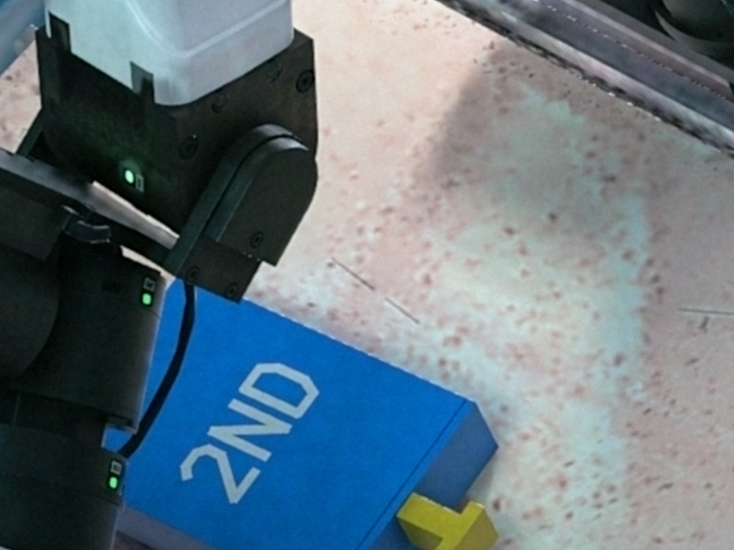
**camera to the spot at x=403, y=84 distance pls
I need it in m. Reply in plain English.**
It's about 1.76 m away.

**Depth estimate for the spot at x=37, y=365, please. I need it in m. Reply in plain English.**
Its depth is about 1.51 m.

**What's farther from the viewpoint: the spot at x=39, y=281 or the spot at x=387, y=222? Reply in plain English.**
Probably the spot at x=387, y=222.

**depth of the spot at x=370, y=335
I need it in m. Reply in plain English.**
The depth is 1.70 m.

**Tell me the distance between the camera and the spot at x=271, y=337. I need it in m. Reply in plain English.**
The spot at x=271, y=337 sits about 1.68 m away.

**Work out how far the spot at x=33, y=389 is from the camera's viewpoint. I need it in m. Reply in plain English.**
Around 1.50 m.

